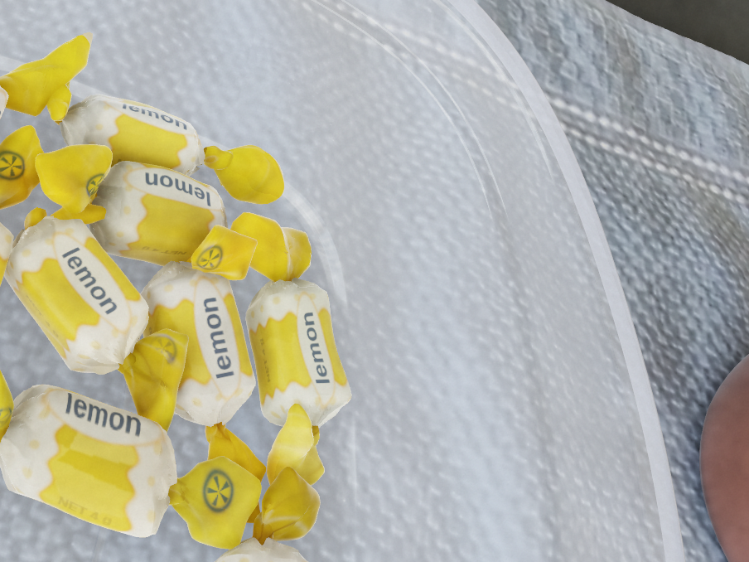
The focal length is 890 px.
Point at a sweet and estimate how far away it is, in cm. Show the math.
Location: (292, 307)
Endpoints: (277, 222), (316, 482)
Size in the image = sqrt((316 - 277)^2 + (482 - 222)^2) = 263 px
Actual size: about 4.5 cm
Depth = focal length * actual size / size in the image = 890 * 4.5 / 263 = 15.2 cm
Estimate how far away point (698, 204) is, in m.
0.281
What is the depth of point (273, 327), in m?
0.156
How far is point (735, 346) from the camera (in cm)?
25.4
